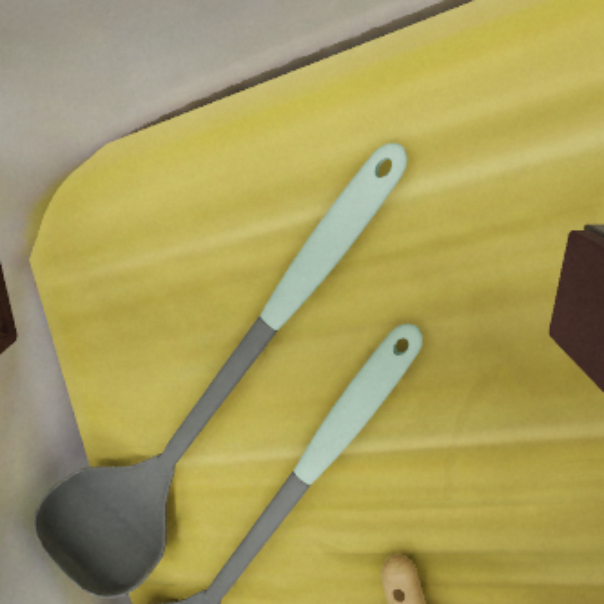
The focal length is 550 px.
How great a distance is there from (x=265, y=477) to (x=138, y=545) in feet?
0.35

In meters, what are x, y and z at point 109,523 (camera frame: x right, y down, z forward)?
(-0.131, 0.150, 0.365)

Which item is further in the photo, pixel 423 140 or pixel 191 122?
pixel 191 122

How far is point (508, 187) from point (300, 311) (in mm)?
120

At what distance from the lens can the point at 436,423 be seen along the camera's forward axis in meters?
0.28

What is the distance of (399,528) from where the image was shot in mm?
302

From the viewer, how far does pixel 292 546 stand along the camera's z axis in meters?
0.33

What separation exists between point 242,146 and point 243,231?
0.04 meters

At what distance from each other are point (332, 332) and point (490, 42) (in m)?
0.15

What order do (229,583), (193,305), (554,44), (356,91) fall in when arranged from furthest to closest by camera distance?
(229,583), (193,305), (356,91), (554,44)

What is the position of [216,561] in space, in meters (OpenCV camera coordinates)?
(-0.057, 0.174, 0.357)

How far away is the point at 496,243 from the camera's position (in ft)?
0.84

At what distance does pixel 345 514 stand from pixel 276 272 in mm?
146

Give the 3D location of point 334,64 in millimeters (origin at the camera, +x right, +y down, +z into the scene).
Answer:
(16, -111, 271)

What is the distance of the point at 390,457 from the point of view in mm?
297

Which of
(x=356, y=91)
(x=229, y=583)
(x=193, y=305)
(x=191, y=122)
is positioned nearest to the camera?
(x=356, y=91)

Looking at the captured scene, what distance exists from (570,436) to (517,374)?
3.9cm

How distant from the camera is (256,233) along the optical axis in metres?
0.30

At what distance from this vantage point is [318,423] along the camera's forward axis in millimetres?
309

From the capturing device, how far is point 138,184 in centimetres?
32.4

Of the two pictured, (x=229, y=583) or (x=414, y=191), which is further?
(x=229, y=583)

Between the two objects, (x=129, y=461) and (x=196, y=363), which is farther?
(x=129, y=461)

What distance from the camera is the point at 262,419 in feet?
1.06
